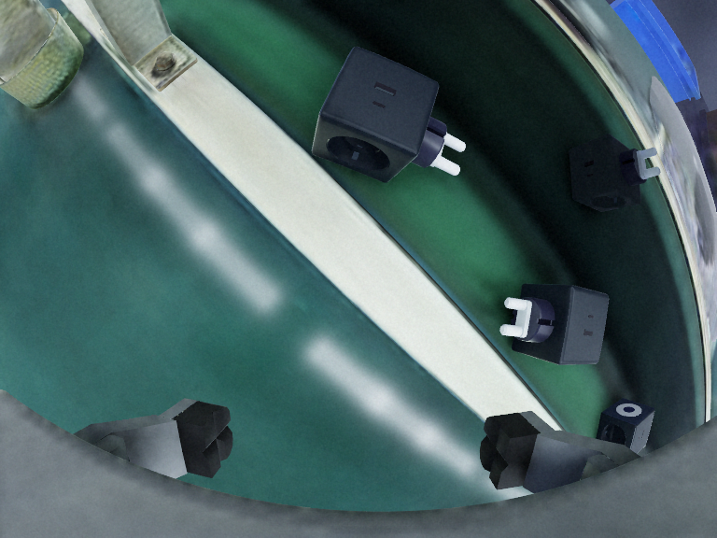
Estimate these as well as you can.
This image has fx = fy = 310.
Query: Need depth of the cream upright post seen at x=153, y=44 from the camera.
A: 0.269 m
B: 0.158 m
Result: B
Query: Could you work out the distance between the black socket cube seen at x=368, y=94 and the cream upright post seen at x=153, y=44?
A: 0.132 m
B: 0.259 m
C: 0.185 m
Result: C
Query: does the camera sit more than 0.2 m from the black socket cube seen at x=368, y=94
A: No
B: Yes
Result: A
Query: Pick the farther one: the spot at pixel x=669, y=133 or the spot at pixel x=12, y=221.
A: the spot at pixel x=669, y=133
B: the spot at pixel x=12, y=221
Result: A
Query: From this vantage point, how far off is the spot at pixel x=47, y=257?
A: 0.063 m
B: 0.041 m
C: 0.098 m
D: 0.153 m
Result: D
Query: What's the z-distance of the spot at pixel x=115, y=315 from the camera?
A: 0.080 m
B: 0.350 m
C: 0.168 m
D: 0.731 m
Result: C
Query: The spot at pixel x=345, y=109 and the spot at pixel x=486, y=270: which of them is farther from the lens?
A: the spot at pixel x=486, y=270
B: the spot at pixel x=345, y=109
Result: A
Query: The spot at pixel x=440, y=113: less than 0.17 m from camera?
A: Yes
B: No
Result: B
